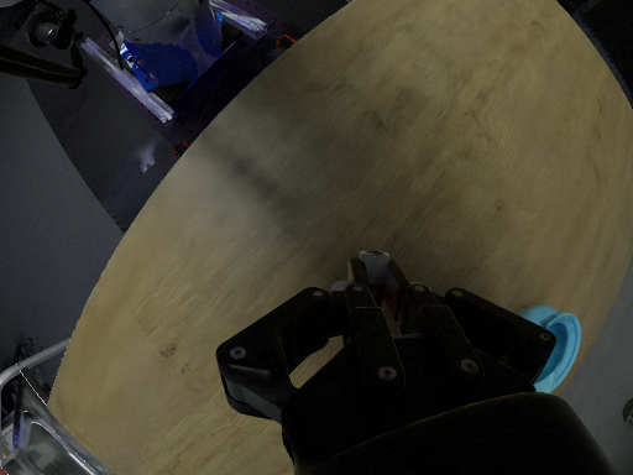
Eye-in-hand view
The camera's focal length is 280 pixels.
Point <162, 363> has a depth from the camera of 261 mm.
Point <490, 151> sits 267 mm from the camera.
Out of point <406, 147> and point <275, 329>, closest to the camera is point <275, 329>.
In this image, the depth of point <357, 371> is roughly 78 mm.
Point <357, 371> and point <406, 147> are 240 mm apart.
